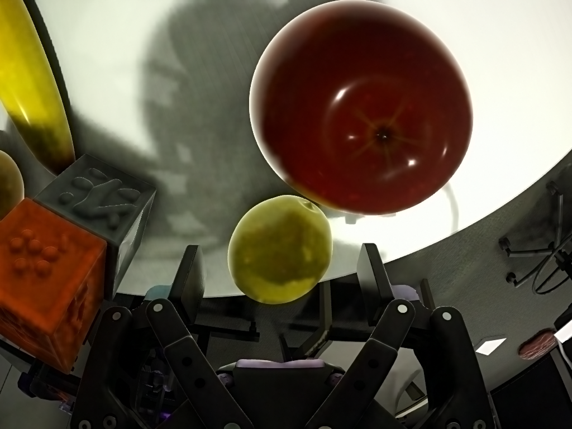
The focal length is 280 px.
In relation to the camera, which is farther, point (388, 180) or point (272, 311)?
point (272, 311)

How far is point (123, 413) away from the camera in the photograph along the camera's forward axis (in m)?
0.06

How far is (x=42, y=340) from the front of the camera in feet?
0.26

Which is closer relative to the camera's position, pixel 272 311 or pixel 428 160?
pixel 428 160

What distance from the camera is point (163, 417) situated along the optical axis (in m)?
0.33

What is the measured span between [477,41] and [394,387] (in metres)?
1.56

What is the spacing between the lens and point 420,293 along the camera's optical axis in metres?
1.41

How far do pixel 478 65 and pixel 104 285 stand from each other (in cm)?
24.2

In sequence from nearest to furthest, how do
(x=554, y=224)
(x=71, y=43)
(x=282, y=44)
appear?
(x=282, y=44), (x=71, y=43), (x=554, y=224)

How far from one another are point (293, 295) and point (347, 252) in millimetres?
68

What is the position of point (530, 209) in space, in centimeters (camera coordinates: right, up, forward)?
(127.5, 2.5, 106.9)

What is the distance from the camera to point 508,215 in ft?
3.58

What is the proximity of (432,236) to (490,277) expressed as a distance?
5.524ft

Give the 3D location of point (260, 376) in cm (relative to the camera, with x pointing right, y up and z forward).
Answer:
(-0.8, -5.3, 8.1)

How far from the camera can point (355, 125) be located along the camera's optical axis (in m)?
0.07

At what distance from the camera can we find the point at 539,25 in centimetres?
9.0

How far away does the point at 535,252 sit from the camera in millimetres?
1057
